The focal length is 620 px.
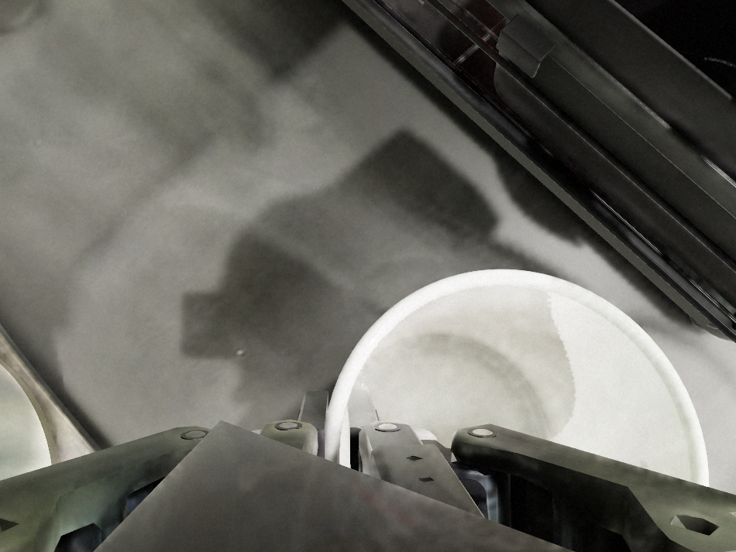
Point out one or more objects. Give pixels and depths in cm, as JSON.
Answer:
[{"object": "black dish rack", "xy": [644, 128], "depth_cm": 18.9}]

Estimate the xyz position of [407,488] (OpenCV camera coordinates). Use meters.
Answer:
(0.005, 0.029, 0.088)

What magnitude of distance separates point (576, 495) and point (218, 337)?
209 millimetres

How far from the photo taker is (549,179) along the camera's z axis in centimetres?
28.3

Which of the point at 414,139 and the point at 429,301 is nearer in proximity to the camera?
the point at 429,301

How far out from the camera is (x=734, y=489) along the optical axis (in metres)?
0.286

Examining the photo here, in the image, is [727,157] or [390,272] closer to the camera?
[727,157]

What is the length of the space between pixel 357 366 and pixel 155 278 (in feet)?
0.581

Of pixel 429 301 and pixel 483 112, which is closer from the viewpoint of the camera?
pixel 429 301

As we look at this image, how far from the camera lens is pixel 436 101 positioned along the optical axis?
12.64 inches

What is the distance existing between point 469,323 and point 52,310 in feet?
0.644

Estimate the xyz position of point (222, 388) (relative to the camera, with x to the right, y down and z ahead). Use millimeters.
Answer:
(-66, 51, 282)

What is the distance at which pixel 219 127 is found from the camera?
311mm

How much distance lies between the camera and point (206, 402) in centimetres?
28.0

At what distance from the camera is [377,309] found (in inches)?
11.59

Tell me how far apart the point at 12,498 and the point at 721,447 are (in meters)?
0.291

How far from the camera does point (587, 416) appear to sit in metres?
0.200

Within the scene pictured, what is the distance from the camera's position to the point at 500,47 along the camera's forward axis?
202 millimetres
